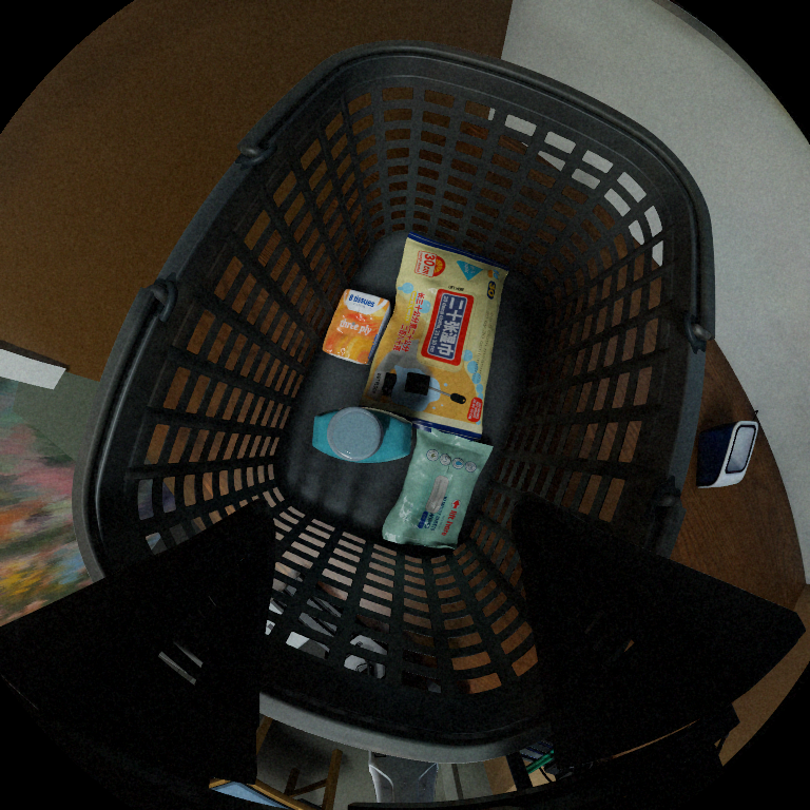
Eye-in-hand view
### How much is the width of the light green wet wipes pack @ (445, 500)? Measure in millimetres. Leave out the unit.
71

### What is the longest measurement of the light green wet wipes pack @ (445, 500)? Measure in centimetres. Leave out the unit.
12.5

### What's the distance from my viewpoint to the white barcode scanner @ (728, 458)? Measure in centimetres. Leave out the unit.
33.4

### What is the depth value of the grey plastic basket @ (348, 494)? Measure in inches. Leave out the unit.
14.3

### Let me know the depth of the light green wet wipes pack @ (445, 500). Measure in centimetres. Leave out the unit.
33.3

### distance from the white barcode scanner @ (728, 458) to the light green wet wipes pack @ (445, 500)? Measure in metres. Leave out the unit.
0.446

